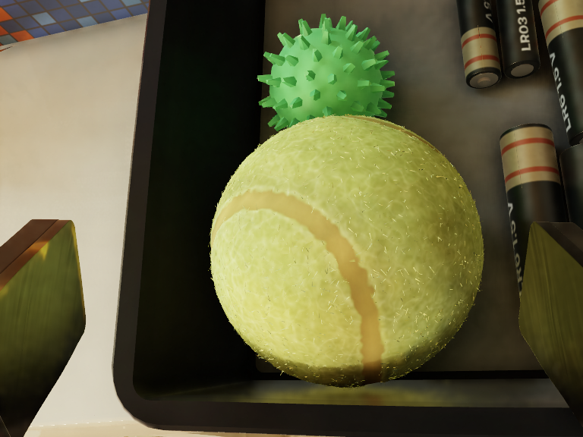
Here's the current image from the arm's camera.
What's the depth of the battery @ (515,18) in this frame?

about 19.2 cm

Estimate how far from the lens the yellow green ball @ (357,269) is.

about 12.7 cm

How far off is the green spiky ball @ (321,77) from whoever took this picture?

about 17.4 cm

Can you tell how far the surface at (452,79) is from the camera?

about 20.2 cm

